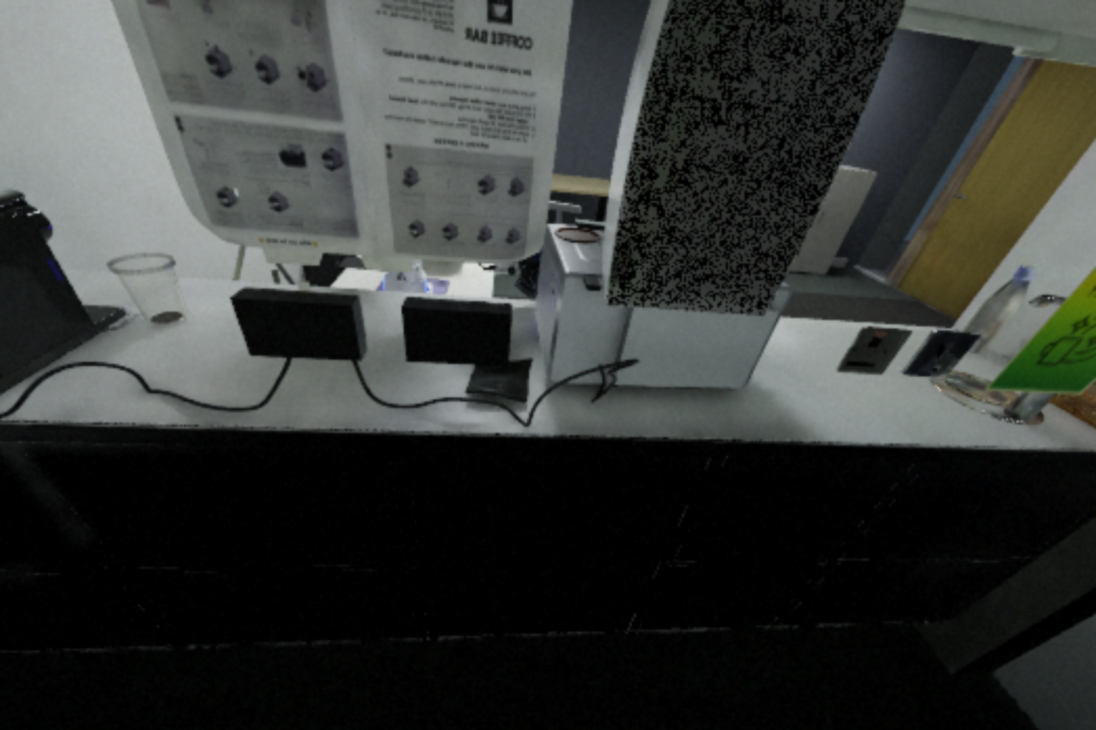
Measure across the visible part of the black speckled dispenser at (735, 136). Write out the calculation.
Real size: about 27.3 cm
Edge pixels: (623, 109), (840, 163)
Size in pixels = sqrt((840 - 623)^2 + (163 - 109)^2) = 224 px
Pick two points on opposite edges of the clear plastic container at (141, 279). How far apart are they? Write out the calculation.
Real size: about 15.5 cm
Edge pixels: (138, 253), (156, 325)
Size in pixels = sqrt((156 - 138)^2 + (325 - 253)^2) = 74 px
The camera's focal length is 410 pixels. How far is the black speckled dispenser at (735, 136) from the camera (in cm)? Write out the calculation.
Depth = focal length * real size / size in pixels = 410 * 27.3 / 224 = 50.0 cm
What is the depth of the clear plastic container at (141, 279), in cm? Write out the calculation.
Depth = focal length * real size / size in pixels = 410 * 15.5 / 74 = 85.9 cm
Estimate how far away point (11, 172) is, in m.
1.157
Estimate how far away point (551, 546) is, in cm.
92.6
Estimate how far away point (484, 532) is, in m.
0.876
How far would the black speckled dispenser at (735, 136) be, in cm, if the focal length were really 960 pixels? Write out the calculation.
Depth = focal length * real size / size in pixels = 960 * 27.3 / 224 = 117.0 cm
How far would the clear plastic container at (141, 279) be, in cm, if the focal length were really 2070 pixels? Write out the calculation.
Depth = focal length * real size / size in pixels = 2070 * 15.5 / 74 = 433.6 cm
